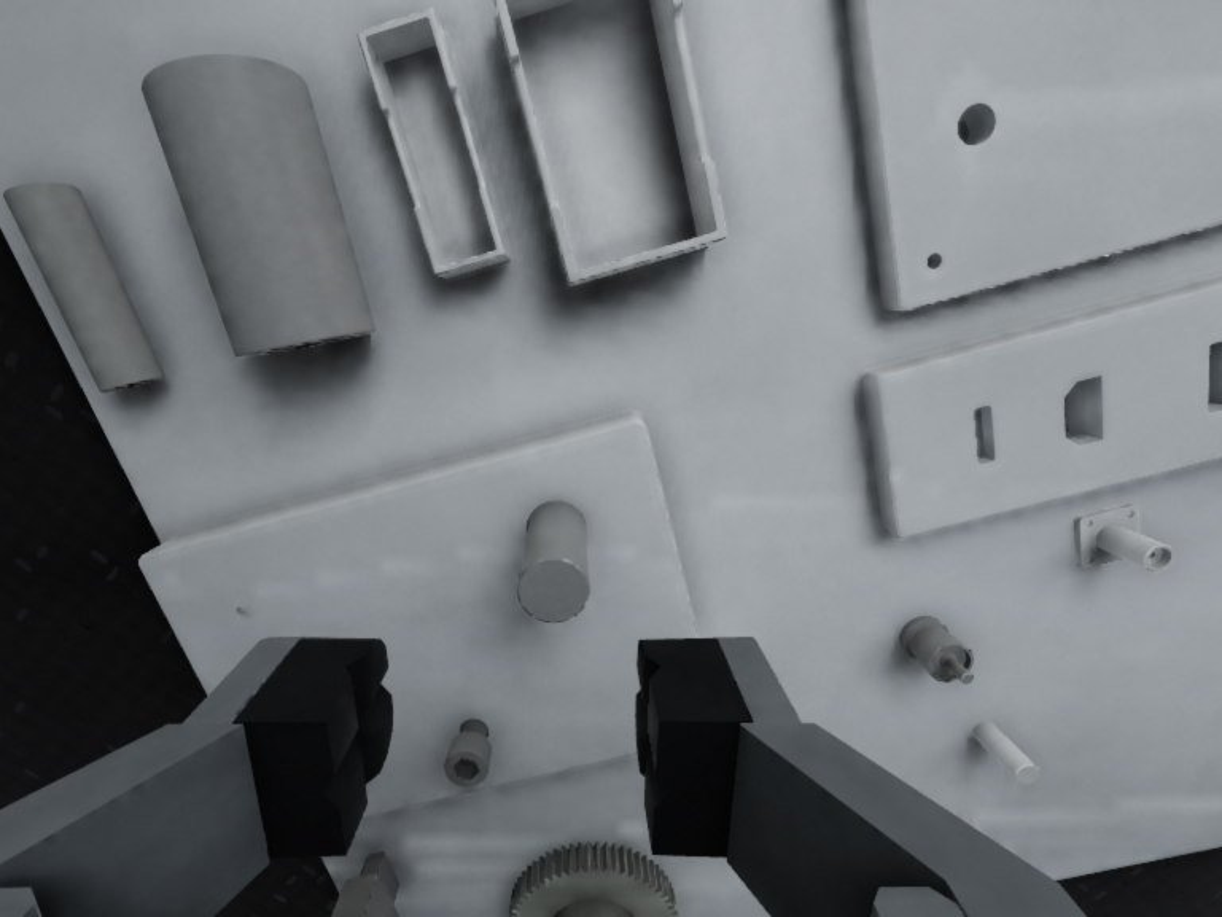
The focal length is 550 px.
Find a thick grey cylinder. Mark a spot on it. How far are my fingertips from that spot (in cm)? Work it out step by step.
Where the fingertips would meet: at (514, 675), depth ≈ 7.6 cm
Thick grey cylinder: at (276, 209), depth ≈ 11.8 cm
Ahead = object depth − fingertip depth = 11.8 − 7.6 = 4.2 cm
Right of the fingertips ≈ -5.5 cm
Down from the fingertips ≈ -8.3 cm
Total distance = √(ahead² + right² + down²) = √(4.2² + (-5.5)² + (-8.3)²) = 10.8 cm
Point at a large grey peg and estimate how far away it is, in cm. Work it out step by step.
Position in the image: (546, 596)
Edge pixels: (521, 561), (588, 561)
Size in pixels = 588 − 521 = 67 px
Real size ≈ 1.5 cm
Depth = focal length × real size ÷ size in pixels = 550 × 1.5 ÷ 67 = 12.3 cm
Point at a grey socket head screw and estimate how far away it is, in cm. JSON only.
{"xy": [468, 764], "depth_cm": 16.4}
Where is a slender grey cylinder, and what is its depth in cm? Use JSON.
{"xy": [101, 344], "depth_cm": 14.1}
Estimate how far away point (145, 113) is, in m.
0.140
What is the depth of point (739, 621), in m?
0.179
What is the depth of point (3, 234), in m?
0.148
